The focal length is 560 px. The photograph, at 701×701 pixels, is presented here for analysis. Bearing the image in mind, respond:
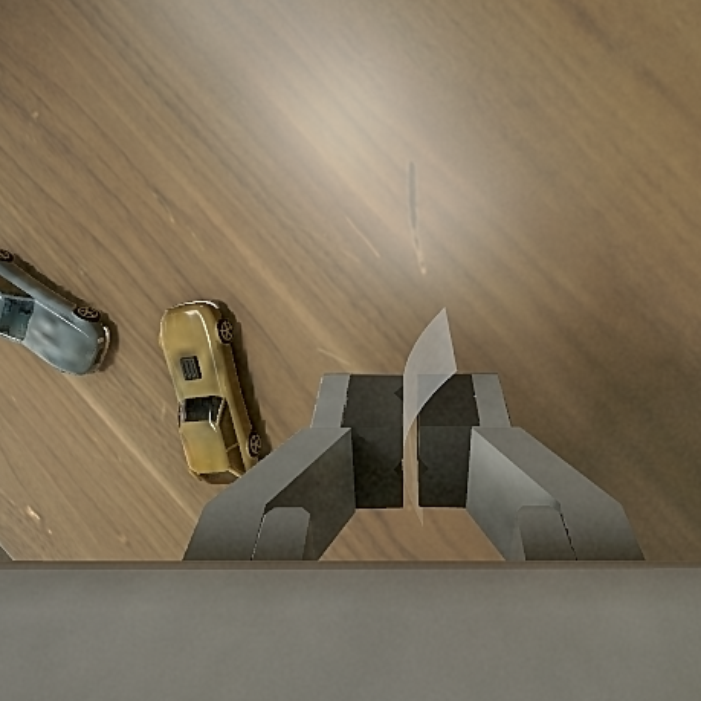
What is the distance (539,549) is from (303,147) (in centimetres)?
16.5

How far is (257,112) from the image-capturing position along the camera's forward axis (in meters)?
0.198

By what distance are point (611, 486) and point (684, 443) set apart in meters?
0.029

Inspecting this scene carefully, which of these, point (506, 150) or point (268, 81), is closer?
point (506, 150)

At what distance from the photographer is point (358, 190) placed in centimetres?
19.4

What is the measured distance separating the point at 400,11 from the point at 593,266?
10.2cm

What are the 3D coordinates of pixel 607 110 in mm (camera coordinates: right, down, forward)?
(78, -73, 160)

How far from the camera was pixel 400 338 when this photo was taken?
0.205 metres

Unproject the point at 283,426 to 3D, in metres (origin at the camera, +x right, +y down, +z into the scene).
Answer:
(-0.026, 0.030, 0.234)

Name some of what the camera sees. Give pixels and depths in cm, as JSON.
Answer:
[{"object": "yellow toy car", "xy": [205, 353], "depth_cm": 22.0}, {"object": "blue toy car", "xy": [38, 312], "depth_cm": 24.0}]

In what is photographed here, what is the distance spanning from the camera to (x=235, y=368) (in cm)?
23.3

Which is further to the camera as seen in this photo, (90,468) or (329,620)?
(90,468)

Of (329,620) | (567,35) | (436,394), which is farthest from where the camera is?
(567,35)

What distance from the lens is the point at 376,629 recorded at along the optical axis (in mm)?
51

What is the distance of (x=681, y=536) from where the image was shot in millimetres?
192

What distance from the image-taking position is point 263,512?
0.074 metres

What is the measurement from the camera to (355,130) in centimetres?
18.8

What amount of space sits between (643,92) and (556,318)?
74 mm
